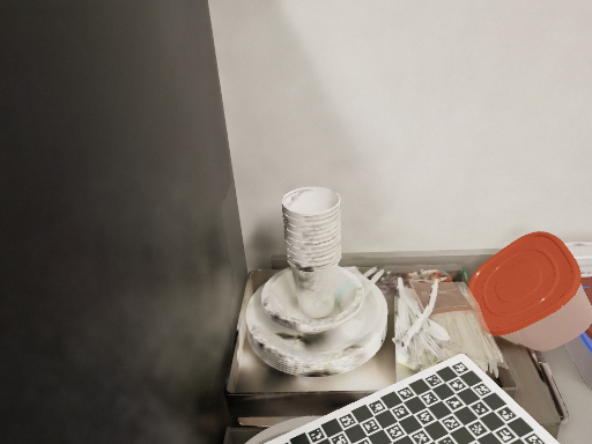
> Tell me the distance from the camera to the white plastic fork at (428, 309).
Around 72.9 centimetres.
> Could you estimate how far the plastic container at (560, 322) is from the camera?
About 66.6 centimetres from the camera.
> From this vantage point, how far off is the spot at (507, 183)?
Roughly 81.1 centimetres.
> What's the camera depth reading for the spot at (380, 158)?
Somewhere near 80.1 centimetres.
> how far away is the spot at (248, 79) from the camera in this shot
It's roughly 74.8 centimetres from the lens.
> In this photo, does the spot at (106, 187) lie less than 60 centimetres from the point the shot was taken from? Write 1 for yes and 0 for no.
1
